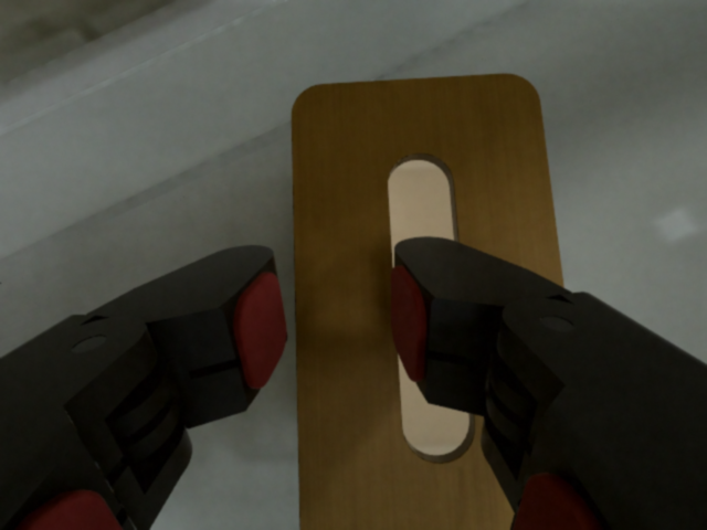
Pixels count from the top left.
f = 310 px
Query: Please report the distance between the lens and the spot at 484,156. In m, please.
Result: 0.151
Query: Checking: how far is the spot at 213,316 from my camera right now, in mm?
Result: 82
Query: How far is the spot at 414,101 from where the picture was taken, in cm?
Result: 15.5
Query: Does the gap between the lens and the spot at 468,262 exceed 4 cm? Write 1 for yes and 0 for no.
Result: 1
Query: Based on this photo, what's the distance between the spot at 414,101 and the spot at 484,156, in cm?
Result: 4.4
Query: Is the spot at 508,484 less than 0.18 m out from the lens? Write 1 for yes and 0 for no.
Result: 1
